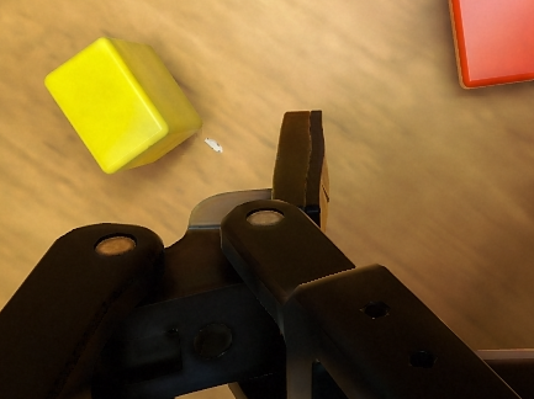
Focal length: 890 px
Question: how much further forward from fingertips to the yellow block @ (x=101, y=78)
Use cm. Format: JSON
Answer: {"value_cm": 4.7}

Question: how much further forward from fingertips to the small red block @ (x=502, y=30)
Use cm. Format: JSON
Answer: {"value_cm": 6.1}

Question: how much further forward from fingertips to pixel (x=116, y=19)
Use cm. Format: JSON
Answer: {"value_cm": 8.9}

